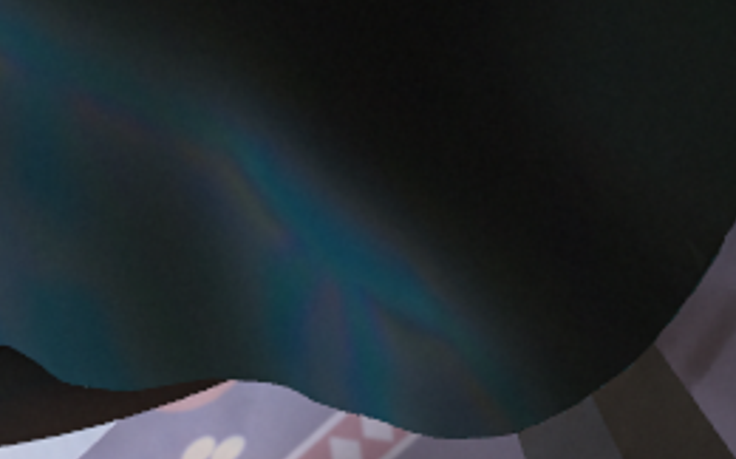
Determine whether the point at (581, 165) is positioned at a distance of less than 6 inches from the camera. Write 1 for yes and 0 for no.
0
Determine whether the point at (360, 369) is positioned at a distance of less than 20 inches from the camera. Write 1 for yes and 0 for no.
1
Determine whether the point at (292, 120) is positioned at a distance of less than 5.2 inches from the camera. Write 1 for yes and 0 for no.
0
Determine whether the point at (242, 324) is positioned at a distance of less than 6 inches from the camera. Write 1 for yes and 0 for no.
0
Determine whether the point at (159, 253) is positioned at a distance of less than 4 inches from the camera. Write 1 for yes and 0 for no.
0
